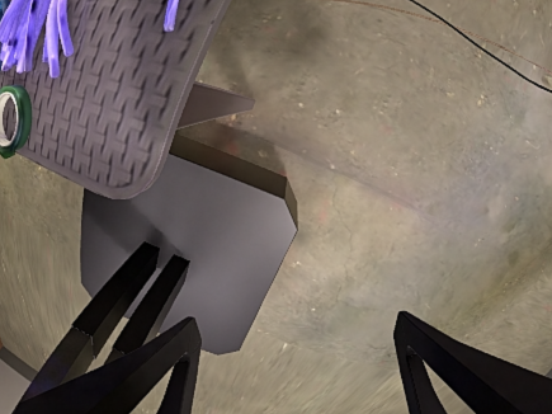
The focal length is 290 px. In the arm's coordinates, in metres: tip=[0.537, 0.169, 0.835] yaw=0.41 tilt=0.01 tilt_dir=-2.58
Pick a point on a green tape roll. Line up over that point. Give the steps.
Green tape roll: pixel (6, 150)
Where the gripper would land: (295, 133)
Gap right in the image ≈ -0.249 m
Gap up in the image ≈ 0.086 m (as if seen from straight overhead; perspective puts the point's pixel below the landing spot)
Image right, in the arm's axes = (cos(yaw), sin(yaw)) = (cos(0.41), sin(0.41)) = (0.917, 0.399)
Image up, in the arm's axes = (-sin(yaw), cos(yaw)) = (-0.399, 0.917)
Move = gap right × image right + gap up × image up = -0.249 × (0.917, 0.399) + 0.086 × (-0.399, 0.917) = (-0.263, -0.020) m
Goal = tip + move = (0.537, 0.169) + (-0.263, -0.020) = (0.274, 0.149) m
Length of the move = √((-0.263)² + (-0.020)²) = 0.264 m
Lined up before the move (within 0.02 m)? 0.264 ≥ 0.02, so no
